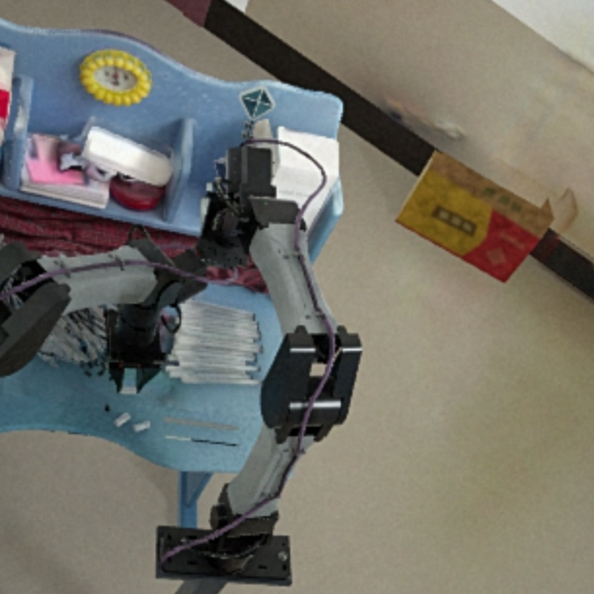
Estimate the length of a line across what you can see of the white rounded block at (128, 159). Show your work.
Real size ≈ 13.9 cm
Opposite edges: (86, 142), (171, 178)
Apparent size = √((171 − 86)² + (178 − 142)²) = 92 px
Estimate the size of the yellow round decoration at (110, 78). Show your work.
Real size ≈ 10.4 cm
Opposite edges: (79, 78), (151, 78)
Apparent size = 151 − 79 = 72 px
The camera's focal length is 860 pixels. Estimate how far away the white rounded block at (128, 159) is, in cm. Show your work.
Depth = focal length × real size / apparent size = 860 × 13.9 / 92 = 129.9 cm
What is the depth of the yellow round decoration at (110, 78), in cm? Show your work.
Depth = focal length × real size / apparent size = 860 × 10.4 / 72 = 124.2 cm
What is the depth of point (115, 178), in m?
1.37
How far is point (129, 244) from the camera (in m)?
1.11
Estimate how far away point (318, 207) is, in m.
1.41
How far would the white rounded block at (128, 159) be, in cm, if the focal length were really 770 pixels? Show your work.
Depth = focal length × real size / apparent size = 770 × 13.9 / 92 = 116.3 cm
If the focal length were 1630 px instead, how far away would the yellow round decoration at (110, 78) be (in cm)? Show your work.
Depth = focal length × real size / apparent size = 1630 × 10.4 / 72 = 235.4 cm
